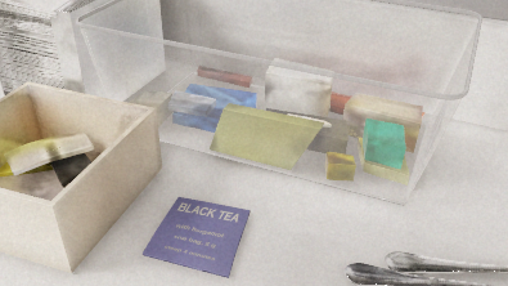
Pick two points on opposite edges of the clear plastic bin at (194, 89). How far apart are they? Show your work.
Actual span ≈ 30.7 cm
Opposite edges: (84, 40), (455, 111)
Span in pixels = √((455 - 84)² + (111 - 40)²) = 378 px
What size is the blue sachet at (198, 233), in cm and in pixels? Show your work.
Actual span ≈ 6.5 cm
Opposite edges: (160, 223), (238, 244)
Span in pixels = √((238 - 160)² + (244 - 223)²) = 81 px
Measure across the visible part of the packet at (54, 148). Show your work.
Actual span ≈ 6.8 cm
Opposite edges: (9, 163), (88, 137)
Span in pixels = √((88 - 9)² + (163 - 137)²) = 83 px
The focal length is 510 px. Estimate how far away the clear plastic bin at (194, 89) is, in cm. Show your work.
Distance = focal length · actual span / span in pixels = 510 · 30.7 / 378 = 41.4 cm
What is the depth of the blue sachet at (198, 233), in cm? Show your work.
Distance = focal length · actual span / span in pixels = 510 · 6.5 / 81 = 40.9 cm
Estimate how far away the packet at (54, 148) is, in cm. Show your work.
Distance = focal length · actual span / span in pixels = 510 · 6.8 / 83 = 41.8 cm
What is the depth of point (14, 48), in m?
0.514
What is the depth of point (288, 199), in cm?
43.4
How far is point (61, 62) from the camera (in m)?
0.490
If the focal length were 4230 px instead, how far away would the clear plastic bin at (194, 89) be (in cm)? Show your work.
Distance = focal length · actual span / span in pixels = 4230 · 30.7 / 378 = 343.5 cm
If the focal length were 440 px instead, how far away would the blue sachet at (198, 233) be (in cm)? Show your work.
Distance = focal length · actual span / span in pixels = 440 · 6.5 / 81 = 35.3 cm
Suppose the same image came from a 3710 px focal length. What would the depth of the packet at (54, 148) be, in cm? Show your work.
Distance = focal length · actual span / span in pixels = 3710 · 6.8 / 83 = 304.0 cm
